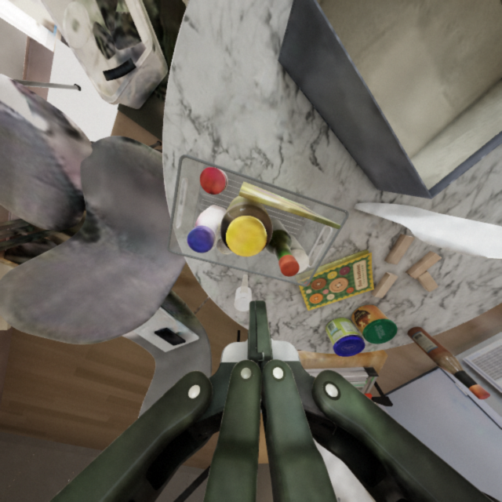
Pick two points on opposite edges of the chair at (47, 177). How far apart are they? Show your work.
Physical span ≈ 61.0 cm
Edges: (47, 82), (47, 229)
Span in the image = 229 − 82 = 147 px
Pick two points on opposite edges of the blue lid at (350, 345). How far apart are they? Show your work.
Physical span ≈ 8.5 cm
Edges: (334, 351), (363, 341)
Span in the image = √((363 − 334)² + (351 − 341)²) = 31 px
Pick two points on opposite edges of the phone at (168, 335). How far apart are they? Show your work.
Physical span ≈ 14.4 cm
Edges: (159, 329), (180, 343)
Span in the image = √((180 − 159)² + (343 − 329)²) = 25 px
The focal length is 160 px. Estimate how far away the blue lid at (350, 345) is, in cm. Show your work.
Distance from the camera = focal length × physical span / span in the image = 160 × 8.5 / 31 = 43.9 cm
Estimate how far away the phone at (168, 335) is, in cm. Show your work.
Distance from the camera = focal length × physical span / span in the image = 160 × 14.4 / 25 = 92.2 cm
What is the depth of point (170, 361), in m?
0.968
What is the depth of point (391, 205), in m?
0.345
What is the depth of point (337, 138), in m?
0.312
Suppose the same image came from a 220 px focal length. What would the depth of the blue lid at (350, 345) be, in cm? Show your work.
Distance from the camera = focal length × physical span / span in the image = 220 × 8.5 / 31 = 60.3 cm
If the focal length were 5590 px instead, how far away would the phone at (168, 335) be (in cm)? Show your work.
Distance from the camera = focal length × physical span / span in the image = 5590 × 14.4 / 25 = 3219.8 cm
